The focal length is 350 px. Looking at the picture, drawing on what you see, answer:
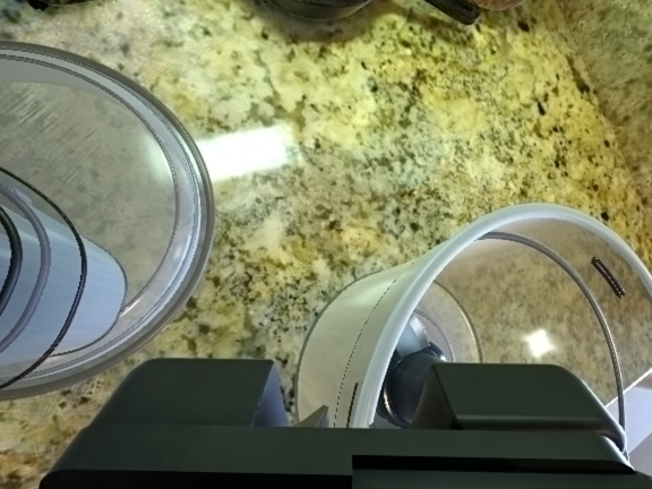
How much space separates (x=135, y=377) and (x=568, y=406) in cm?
5.3

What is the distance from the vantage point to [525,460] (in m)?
0.033

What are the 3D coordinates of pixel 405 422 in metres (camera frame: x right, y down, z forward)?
(0.054, 0.120, 0.229)

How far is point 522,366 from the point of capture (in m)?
0.046

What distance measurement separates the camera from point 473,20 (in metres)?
0.346

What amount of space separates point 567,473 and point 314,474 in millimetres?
25

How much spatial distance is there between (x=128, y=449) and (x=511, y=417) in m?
0.041

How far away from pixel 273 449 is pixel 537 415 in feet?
0.097

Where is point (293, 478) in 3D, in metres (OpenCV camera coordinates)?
(-0.003, 0.022, 0.032)

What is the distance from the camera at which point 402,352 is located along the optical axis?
0.234 meters

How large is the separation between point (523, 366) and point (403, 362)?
0.197 meters

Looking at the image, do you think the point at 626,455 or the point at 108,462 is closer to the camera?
the point at 108,462

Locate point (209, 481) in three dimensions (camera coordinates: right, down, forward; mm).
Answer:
(-11, 23, 33)

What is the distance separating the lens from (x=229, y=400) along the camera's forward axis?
1.63 inches

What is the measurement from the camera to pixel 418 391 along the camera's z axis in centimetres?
20.4

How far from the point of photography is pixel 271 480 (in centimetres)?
3.3

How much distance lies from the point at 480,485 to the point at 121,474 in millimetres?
34

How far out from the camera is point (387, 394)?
8.93 inches

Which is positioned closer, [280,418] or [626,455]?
[280,418]

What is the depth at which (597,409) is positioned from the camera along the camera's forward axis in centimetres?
3.9
